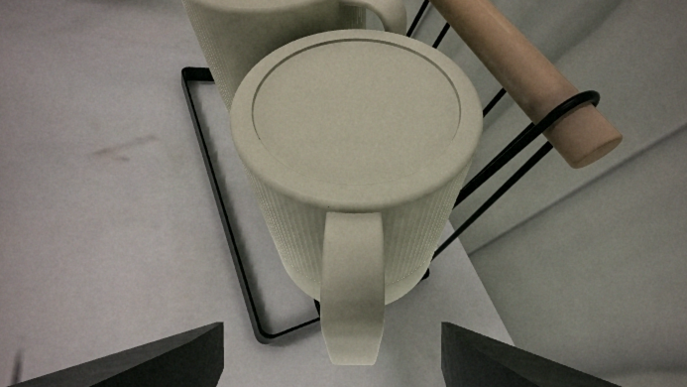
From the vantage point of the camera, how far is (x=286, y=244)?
127mm

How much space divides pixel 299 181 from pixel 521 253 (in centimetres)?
22.3

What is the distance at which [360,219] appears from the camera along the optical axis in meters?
0.088

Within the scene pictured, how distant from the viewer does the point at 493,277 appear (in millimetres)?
277

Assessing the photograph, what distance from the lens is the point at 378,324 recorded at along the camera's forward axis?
0.258 ft

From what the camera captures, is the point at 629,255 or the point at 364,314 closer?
the point at 364,314

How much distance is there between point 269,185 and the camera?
9.3cm

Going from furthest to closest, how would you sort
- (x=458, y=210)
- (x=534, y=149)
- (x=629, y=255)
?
1. (x=458, y=210)
2. (x=534, y=149)
3. (x=629, y=255)

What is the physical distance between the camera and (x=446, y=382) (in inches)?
2.69

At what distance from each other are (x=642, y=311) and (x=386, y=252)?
0.179 meters

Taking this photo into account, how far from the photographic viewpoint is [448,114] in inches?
4.17

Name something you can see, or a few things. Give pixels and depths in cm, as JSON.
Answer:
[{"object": "black wire cup rack", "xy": [537, 93], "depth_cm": 9.9}, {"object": "cream mug", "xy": [325, 143], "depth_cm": 10.1}]

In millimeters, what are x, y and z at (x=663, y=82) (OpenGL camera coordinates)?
(172, 60, -177)

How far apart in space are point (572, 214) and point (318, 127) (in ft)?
0.649

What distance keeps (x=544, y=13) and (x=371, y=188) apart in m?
0.231

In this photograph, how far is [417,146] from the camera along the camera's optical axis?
9.9cm

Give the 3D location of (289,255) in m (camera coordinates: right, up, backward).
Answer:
(-0.021, -0.024, -0.135)

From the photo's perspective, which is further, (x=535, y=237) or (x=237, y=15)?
(x=535, y=237)
